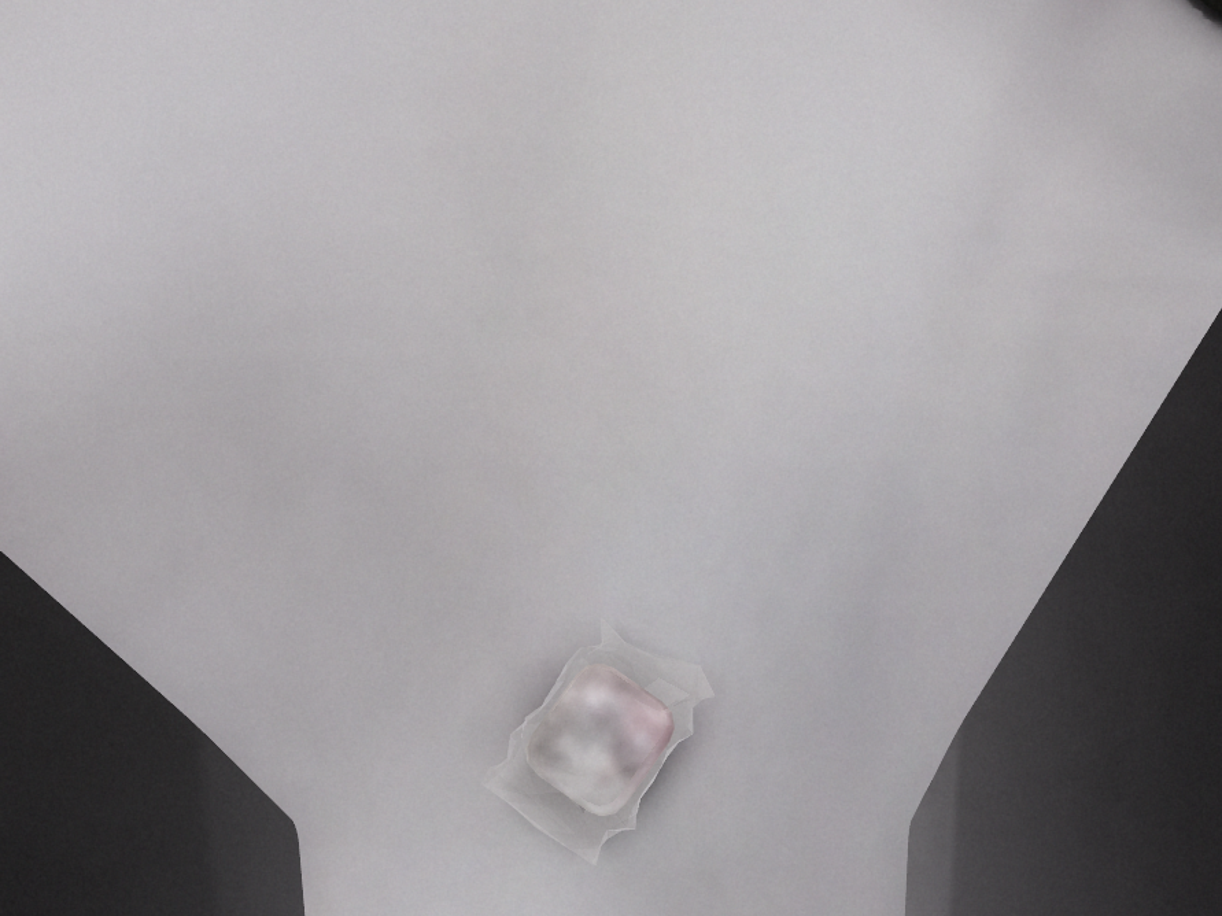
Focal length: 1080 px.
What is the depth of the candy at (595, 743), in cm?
12.8
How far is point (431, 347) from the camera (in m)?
0.147
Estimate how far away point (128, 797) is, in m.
0.059
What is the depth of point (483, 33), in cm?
16.2
